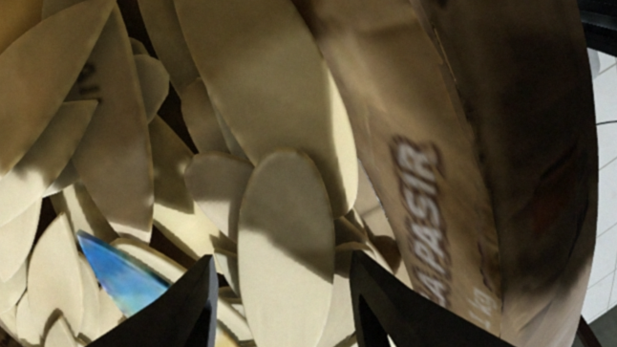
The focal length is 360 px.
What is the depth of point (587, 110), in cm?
8.2
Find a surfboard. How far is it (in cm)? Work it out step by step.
Location: (283, 249)
Edge pixels: (237, 264), (334, 264)
Apparent span = 334 - 237 = 97 px
Real span: about 3.2 cm
Distance from the camera = focal length * real span / apparent span = 360 * 3.2 / 97 = 11.9 cm
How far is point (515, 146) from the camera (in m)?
0.074
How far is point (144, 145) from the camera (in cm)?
10.5
